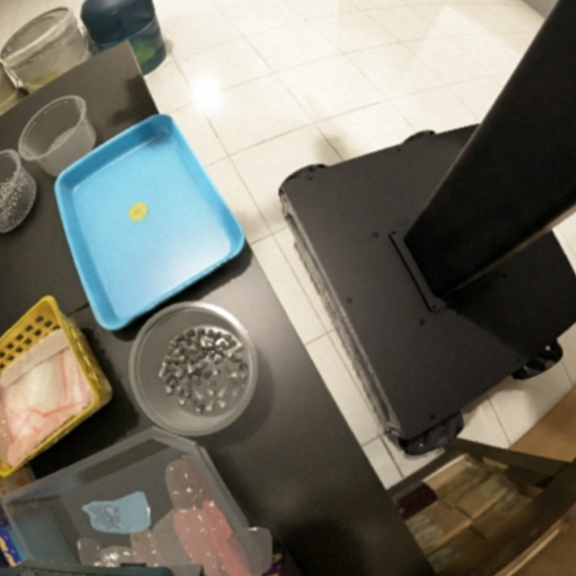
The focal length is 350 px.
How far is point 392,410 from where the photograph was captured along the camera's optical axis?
56.9 centimetres

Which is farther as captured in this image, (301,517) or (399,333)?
(399,333)

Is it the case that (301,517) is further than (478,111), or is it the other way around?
(478,111)

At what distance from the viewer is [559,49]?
0.18 metres

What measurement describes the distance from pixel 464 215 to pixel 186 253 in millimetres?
362

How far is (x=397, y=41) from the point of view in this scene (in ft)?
3.98

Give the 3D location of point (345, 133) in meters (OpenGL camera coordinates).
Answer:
(0.181, 0.501, -1.047)

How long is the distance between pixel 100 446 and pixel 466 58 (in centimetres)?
180.6

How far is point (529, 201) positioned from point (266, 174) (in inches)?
31.81

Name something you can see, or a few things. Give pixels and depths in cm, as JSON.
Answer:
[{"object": "empty clear cup", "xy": [53, 124], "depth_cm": 43.0}, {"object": "blue tray", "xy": [165, 222], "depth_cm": 40.1}]

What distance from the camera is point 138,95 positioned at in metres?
0.47

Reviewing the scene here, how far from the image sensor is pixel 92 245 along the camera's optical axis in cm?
39.5

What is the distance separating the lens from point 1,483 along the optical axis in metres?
0.26

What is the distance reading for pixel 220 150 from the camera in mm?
1030

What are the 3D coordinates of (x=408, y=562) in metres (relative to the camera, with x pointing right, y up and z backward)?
(0.131, -0.307, -0.290)

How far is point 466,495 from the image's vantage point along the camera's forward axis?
0.55m

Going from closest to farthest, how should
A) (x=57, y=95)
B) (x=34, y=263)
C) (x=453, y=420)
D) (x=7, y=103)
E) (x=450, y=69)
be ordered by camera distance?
1. (x=34, y=263)
2. (x=57, y=95)
3. (x=453, y=420)
4. (x=7, y=103)
5. (x=450, y=69)

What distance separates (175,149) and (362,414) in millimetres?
712
